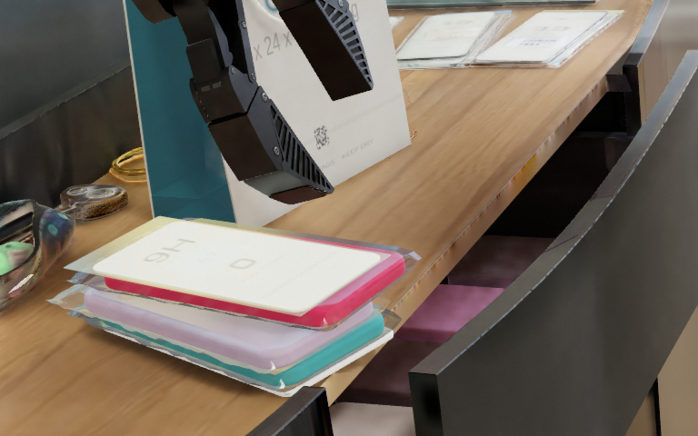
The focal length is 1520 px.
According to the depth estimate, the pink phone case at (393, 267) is 80.5 cm from the camera.
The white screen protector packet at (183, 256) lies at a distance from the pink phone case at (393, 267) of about 12.6 cm.
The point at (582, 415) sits 91.1 cm from the camera.
